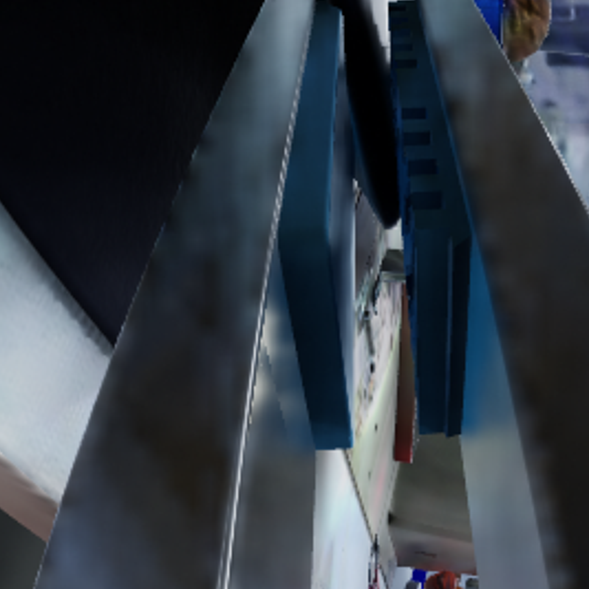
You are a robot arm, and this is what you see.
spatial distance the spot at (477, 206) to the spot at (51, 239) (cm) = 9
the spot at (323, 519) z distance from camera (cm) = 35
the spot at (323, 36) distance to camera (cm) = 6
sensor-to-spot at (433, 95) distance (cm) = 5
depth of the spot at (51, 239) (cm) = 12
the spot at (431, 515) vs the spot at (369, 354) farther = spot at (431, 515)
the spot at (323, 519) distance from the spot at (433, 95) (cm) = 33
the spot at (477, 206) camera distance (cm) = 4
